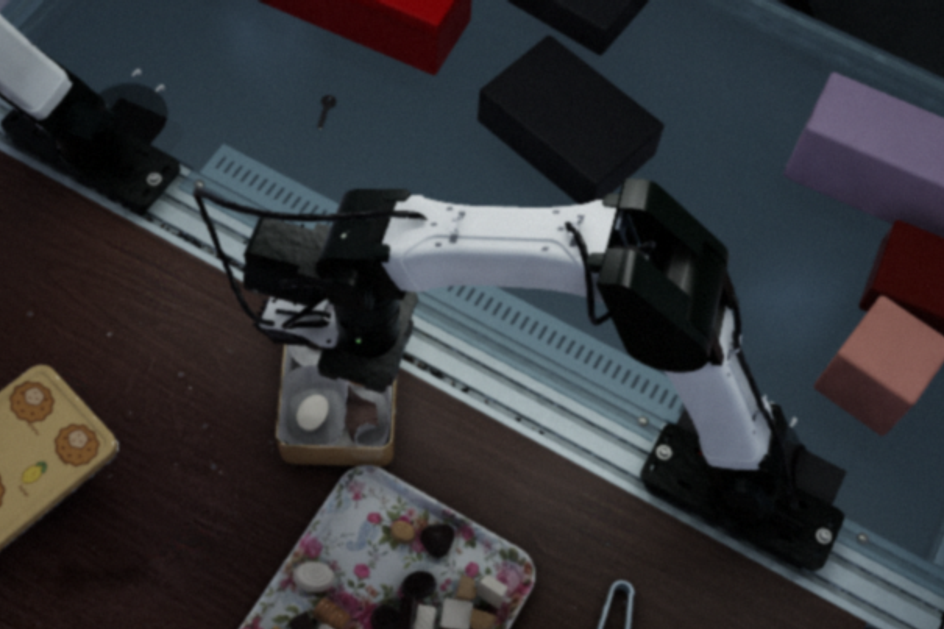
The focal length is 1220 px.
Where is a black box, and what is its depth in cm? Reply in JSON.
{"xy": [576, 130], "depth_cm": 135.4}
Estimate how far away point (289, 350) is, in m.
1.26
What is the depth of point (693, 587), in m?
1.20
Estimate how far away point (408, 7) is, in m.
1.37
